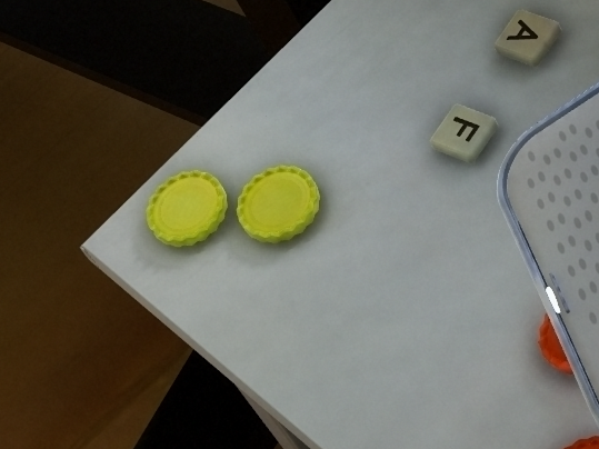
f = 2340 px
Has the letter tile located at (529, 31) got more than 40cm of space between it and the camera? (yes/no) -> Yes.
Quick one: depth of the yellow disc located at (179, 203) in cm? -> 89.8
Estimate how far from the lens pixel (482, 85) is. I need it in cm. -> 88.6
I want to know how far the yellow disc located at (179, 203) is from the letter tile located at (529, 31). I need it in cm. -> 14.8
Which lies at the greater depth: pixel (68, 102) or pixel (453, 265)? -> pixel (68, 102)
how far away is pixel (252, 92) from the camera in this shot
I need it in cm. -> 92.3
